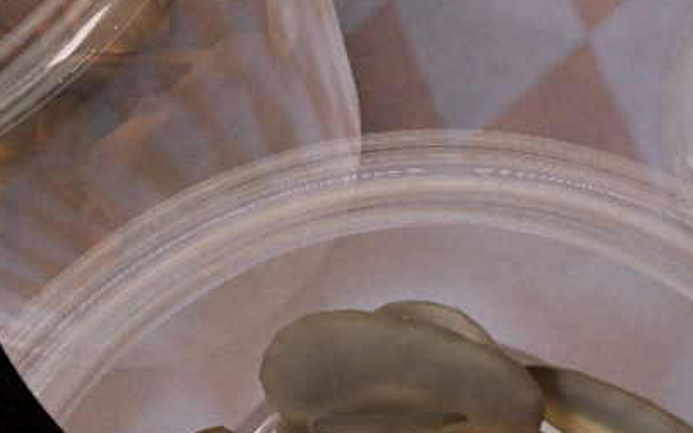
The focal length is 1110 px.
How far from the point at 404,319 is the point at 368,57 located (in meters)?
0.087

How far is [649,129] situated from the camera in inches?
7.92

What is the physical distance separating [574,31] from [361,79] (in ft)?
0.134

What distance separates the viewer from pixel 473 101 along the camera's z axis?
0.206m

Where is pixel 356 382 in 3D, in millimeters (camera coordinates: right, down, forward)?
(1, 21, 139)

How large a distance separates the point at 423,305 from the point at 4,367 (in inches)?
4.66

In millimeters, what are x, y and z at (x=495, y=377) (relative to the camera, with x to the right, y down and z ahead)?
(18, 20, 136)

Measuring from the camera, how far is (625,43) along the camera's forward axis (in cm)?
20.5

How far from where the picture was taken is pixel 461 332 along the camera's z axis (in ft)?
0.439

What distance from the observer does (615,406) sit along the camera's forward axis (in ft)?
0.441

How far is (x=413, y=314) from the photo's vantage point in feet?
0.444

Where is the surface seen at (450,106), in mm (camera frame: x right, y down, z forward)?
(19, -20, 206)

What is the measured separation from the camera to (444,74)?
0.680 ft

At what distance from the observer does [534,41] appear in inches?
8.15

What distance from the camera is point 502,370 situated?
13.6cm

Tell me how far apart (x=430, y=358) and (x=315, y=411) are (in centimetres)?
1.7
